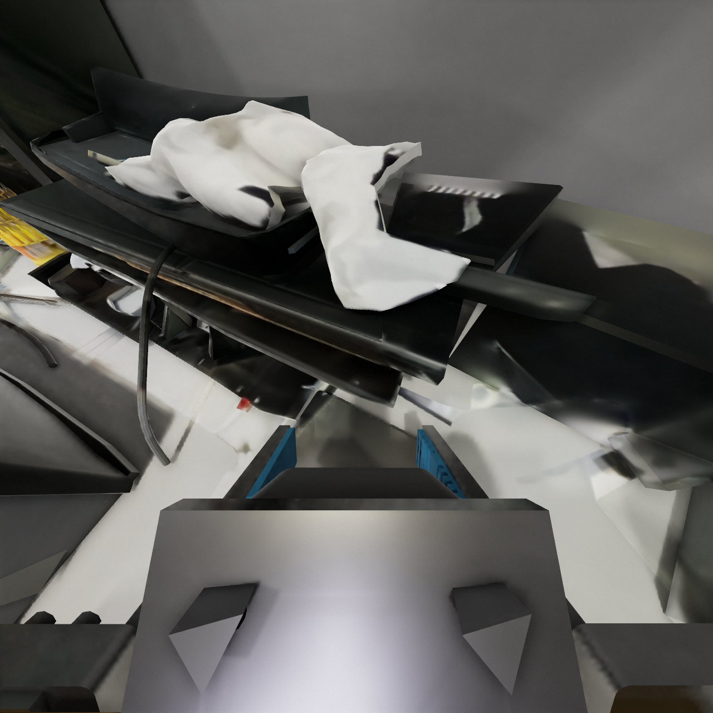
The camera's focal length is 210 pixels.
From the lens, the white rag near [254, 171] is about 11.5cm away.
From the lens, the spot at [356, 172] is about 11.3cm away.
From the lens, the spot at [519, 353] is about 13.9cm away.
